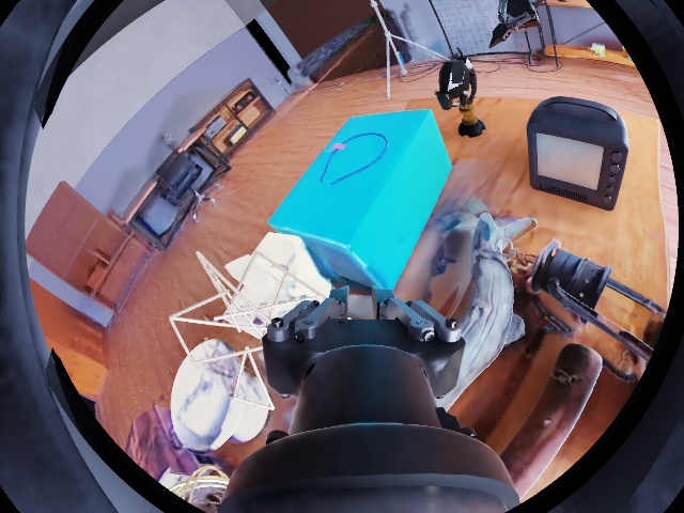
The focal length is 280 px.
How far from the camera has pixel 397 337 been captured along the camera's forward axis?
124mm

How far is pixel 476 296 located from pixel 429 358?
0.27 meters

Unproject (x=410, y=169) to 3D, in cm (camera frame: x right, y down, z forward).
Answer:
(12.0, -15.2, 46.8)

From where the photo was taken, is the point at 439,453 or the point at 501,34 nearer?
the point at 439,453

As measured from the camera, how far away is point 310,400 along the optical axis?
7.2 centimetres

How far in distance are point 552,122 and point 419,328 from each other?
1.435 feet

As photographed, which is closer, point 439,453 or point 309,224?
point 439,453

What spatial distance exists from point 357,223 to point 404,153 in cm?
15.7

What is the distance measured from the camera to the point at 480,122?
60.4 cm

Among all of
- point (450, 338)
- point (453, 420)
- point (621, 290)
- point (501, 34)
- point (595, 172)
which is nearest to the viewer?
point (453, 420)

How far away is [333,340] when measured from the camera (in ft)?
0.40

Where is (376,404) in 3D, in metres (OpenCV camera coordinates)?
(0.008, 0.036, 0.062)

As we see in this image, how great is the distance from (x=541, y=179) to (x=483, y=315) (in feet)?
1.03

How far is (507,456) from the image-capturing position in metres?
0.24

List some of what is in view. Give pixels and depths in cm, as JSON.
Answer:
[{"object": "bright blue box", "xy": [407, 187], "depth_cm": 47.1}, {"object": "geometric wireframe model", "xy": [210, 266], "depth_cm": 31.9}, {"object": "black faceted sculpture", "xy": [455, 87], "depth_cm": 50.7}, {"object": "grey driftwood branch", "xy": [478, 329], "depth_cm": 30.4}, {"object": "small black portable television", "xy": [563, 150], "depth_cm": 34.1}]

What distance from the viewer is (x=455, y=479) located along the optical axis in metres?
0.03

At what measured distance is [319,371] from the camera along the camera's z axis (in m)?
0.09

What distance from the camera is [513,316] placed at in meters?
0.33
